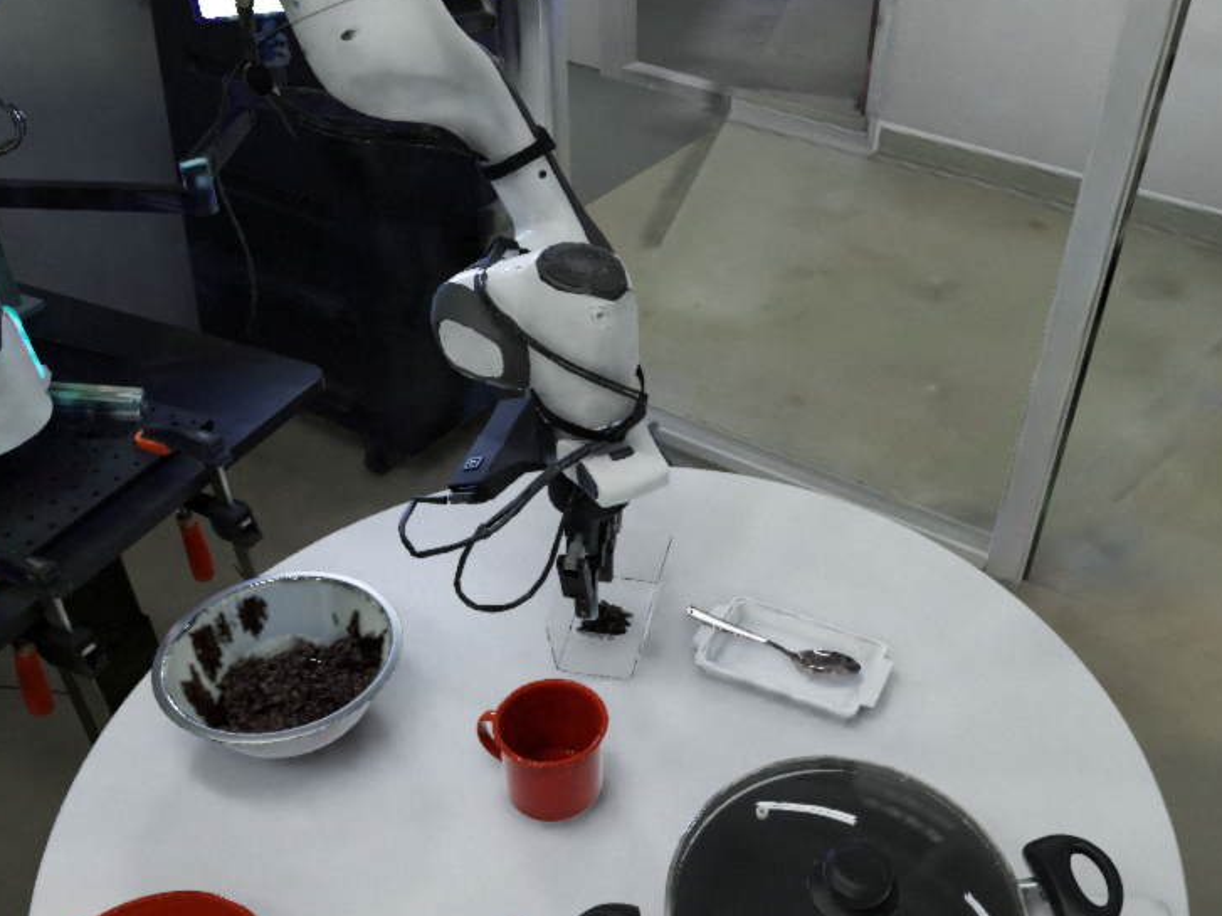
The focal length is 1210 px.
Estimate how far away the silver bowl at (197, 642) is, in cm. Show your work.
True span ≈ 19.7 cm
Edges: (153, 664), (396, 664)
Apparent span = 396 - 153 = 243 px
Distance from the camera = focal length · true span / apparent span = 1210 · 19.7 / 243 = 98.1 cm
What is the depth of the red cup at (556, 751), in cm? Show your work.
True span ≈ 11.3 cm
Edges: (523, 685), (585, 809)
Apparent span = √((585 - 523)² + (809 - 685)²) = 139 px
Distance from the camera = focal length · true span / apparent span = 1210 · 11.3 / 139 = 98.4 cm
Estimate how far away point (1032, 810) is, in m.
1.022
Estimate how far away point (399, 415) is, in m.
2.377
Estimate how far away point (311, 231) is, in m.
2.215
